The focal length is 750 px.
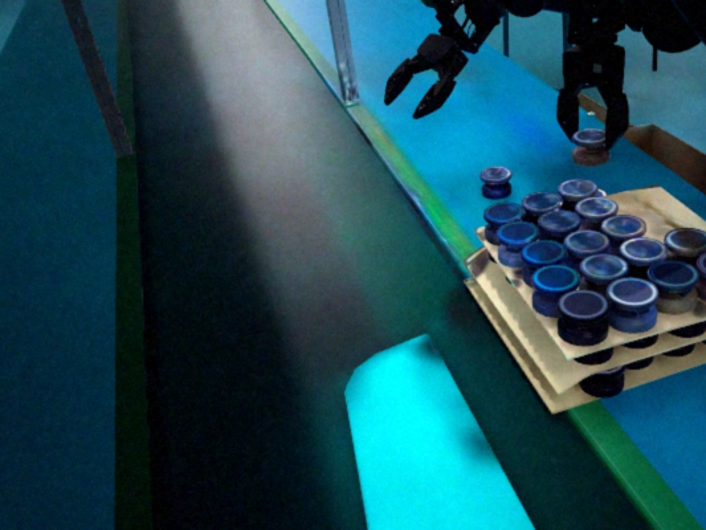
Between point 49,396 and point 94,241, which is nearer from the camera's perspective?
point 49,396

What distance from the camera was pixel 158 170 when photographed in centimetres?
181.8

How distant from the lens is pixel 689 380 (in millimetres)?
967

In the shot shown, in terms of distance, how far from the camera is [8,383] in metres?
1.188

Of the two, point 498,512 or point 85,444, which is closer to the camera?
point 498,512

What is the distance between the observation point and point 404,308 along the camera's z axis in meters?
1.213

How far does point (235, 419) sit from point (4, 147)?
4.512ft

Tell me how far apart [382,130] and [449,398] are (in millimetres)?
933

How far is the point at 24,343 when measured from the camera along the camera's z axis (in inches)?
50.08

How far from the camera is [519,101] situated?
71.36 inches

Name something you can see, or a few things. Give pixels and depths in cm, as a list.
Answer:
- spool-shaped cylinder [661, 274]: 93.8 cm
- bright cyan sheet [402, 433]: 96.3 cm

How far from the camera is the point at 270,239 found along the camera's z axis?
4.798 ft

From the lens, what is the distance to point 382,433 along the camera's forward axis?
96.9 cm

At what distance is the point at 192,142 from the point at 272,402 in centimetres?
103.6

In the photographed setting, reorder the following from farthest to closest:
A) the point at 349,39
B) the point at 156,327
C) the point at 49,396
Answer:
the point at 349,39, the point at 156,327, the point at 49,396

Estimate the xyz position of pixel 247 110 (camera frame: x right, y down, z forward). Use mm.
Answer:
(-288, -420, 2065)

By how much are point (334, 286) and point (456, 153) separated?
0.506 metres

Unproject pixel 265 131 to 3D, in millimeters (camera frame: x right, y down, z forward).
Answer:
(-221, -337, 1920)
